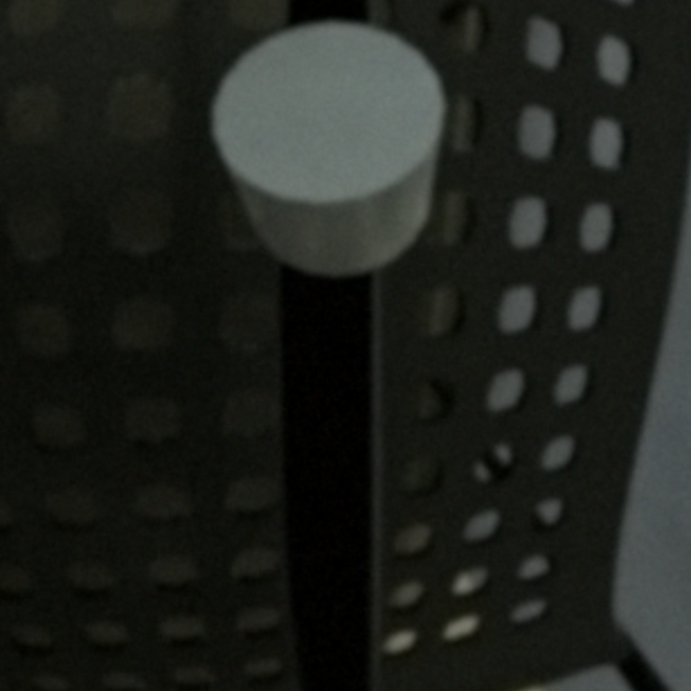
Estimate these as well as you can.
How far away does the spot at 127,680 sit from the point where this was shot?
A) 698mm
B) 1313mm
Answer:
A
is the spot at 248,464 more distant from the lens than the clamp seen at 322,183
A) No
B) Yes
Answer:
B
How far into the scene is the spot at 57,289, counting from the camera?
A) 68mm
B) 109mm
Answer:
B
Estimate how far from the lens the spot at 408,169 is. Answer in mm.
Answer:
24mm
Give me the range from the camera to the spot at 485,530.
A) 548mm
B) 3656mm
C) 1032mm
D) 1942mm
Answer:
A
